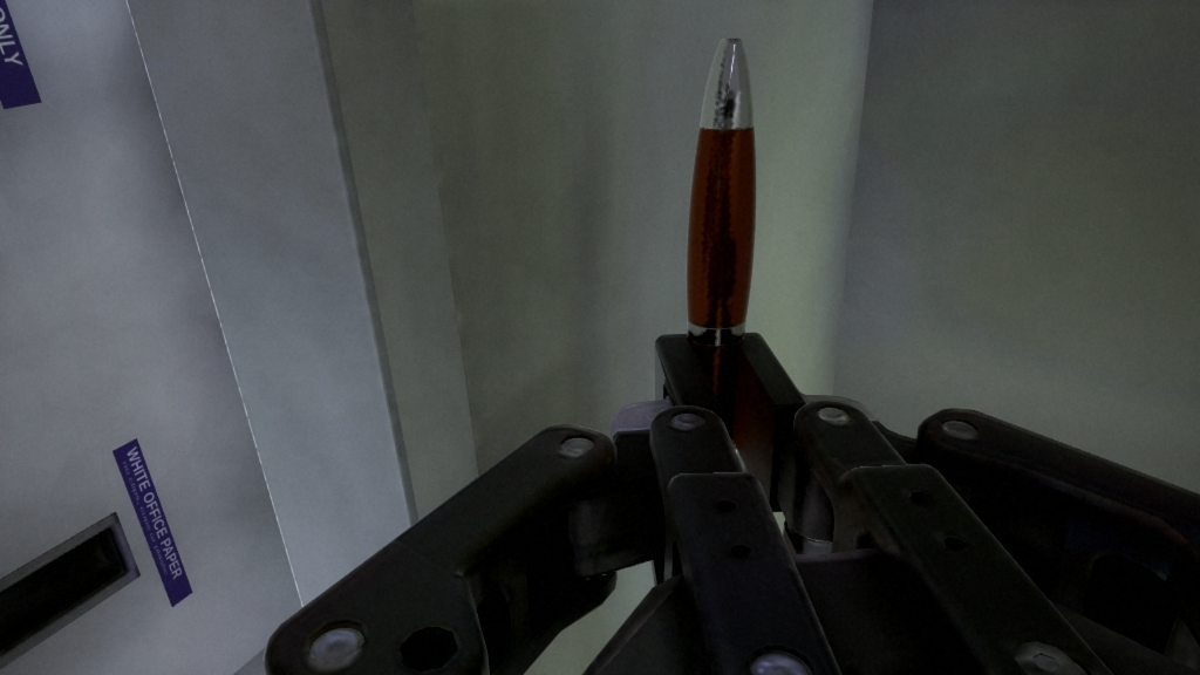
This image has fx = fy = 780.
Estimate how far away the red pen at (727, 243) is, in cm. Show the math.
Physical size ≈ 1.3 cm
Edge pixels: (686, 241), (754, 245)
Apparent size = √((754 − 686)² + (245 − 241)²) = 68 px
Distance from the camera = focal length × physical size ÷ apparent size = 780 × 1.3 ÷ 68 = 14.9 cm
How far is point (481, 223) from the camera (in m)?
0.136
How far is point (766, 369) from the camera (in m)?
0.150
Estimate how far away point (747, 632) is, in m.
0.077
